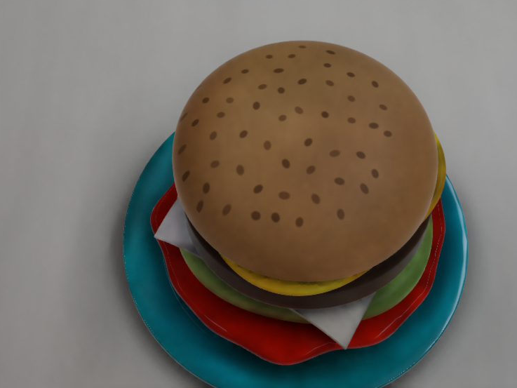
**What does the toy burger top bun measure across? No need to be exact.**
6 centimeters

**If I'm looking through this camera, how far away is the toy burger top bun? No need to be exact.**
19 centimeters

